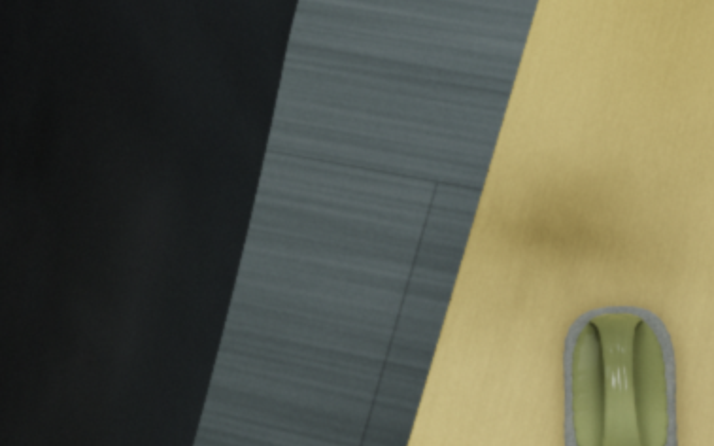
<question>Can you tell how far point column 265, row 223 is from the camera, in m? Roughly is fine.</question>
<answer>approximately 1.9 m</answer>
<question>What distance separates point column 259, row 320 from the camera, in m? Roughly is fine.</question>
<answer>approximately 1.8 m</answer>
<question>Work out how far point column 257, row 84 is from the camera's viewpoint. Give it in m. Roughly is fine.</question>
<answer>approximately 1.9 m</answer>
